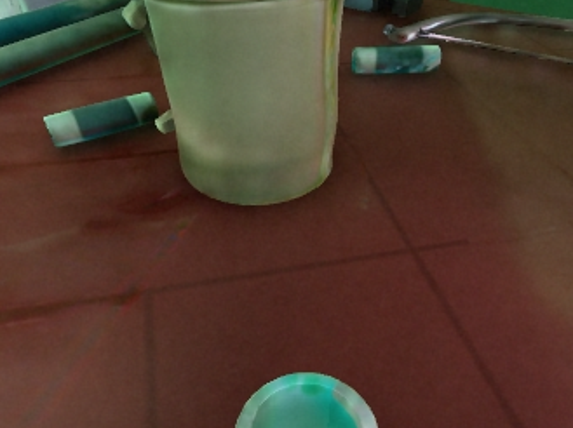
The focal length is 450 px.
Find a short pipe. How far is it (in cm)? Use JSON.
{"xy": [75, 127], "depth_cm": 28.4}
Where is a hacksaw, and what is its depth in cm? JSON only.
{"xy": [492, 18], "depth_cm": 47.2}
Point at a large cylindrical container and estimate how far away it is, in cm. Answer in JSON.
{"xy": [235, 49], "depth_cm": 19.2}
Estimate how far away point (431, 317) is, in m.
0.191
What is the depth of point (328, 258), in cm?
21.8
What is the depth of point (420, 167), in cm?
27.6
